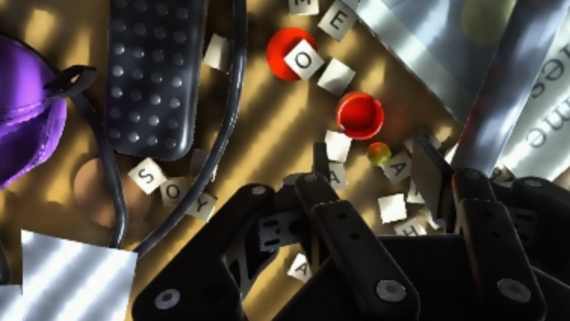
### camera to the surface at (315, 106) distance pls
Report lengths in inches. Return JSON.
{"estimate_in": 9.0}

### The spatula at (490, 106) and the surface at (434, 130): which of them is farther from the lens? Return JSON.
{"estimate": "surface at (434, 130)"}

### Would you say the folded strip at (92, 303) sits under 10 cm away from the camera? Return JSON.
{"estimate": false}

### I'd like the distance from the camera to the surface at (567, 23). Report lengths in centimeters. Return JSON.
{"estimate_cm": 18.1}

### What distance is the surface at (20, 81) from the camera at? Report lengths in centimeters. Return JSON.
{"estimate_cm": 18.5}

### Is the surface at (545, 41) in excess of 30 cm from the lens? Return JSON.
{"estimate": false}

